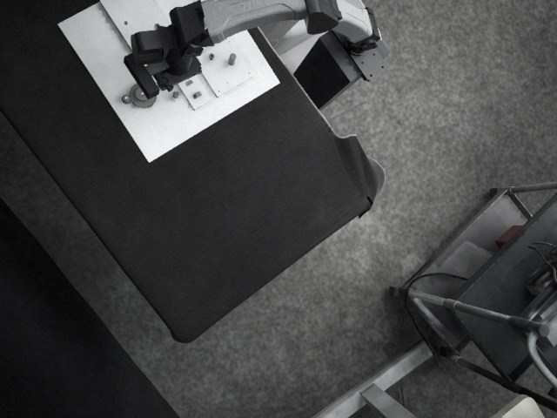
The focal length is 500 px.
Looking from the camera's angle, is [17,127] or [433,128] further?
[433,128]

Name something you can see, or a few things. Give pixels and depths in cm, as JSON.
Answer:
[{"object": "cart", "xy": [477, 284], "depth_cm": 172.3}]

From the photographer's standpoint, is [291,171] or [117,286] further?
[117,286]

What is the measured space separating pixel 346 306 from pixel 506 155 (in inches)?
39.79

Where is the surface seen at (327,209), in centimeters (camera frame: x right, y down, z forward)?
(12.6, 0.1, 127.7)

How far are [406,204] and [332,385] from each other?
2.726 ft

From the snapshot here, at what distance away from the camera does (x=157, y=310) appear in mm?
1186

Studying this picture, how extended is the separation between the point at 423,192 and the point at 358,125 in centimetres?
41.0

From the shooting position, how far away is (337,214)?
128.1 cm

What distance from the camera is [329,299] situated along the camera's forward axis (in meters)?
2.083

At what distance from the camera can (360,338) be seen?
2.103 metres

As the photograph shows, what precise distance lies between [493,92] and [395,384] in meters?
1.374

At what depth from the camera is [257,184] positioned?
49.01 inches

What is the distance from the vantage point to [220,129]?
48.53 inches

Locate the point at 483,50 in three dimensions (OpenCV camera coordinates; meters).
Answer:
(0.933, -0.719, 2.263)

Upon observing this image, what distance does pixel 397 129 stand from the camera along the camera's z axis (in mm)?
2169

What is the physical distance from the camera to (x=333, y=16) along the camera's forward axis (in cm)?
93.5
